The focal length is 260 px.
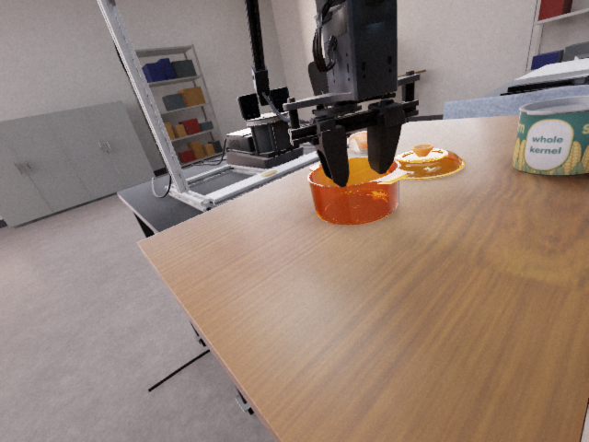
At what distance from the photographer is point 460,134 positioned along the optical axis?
42.2cm

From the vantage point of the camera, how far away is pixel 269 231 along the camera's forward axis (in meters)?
0.26

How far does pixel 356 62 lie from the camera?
14.8 centimetres

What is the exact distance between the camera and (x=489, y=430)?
8.9cm

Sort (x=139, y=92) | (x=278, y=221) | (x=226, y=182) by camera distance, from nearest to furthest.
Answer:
1. (x=278, y=221)
2. (x=139, y=92)
3. (x=226, y=182)

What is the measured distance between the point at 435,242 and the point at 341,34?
147 mm

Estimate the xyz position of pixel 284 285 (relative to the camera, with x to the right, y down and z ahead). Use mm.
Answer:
(-7, 44, 178)

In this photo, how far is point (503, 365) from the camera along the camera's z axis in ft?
0.35

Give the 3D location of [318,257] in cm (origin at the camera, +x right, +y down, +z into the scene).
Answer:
(1.8, 2.8, 20.0)

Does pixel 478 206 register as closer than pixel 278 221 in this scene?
Yes

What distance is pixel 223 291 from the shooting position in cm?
18.7

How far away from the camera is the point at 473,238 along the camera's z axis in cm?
18.2

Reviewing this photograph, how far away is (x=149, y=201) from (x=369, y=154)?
548 millimetres

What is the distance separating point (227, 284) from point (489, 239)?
0.18m

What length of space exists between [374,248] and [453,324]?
0.08 meters

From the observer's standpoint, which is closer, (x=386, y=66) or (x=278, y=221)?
(x=386, y=66)

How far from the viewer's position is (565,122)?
218 mm
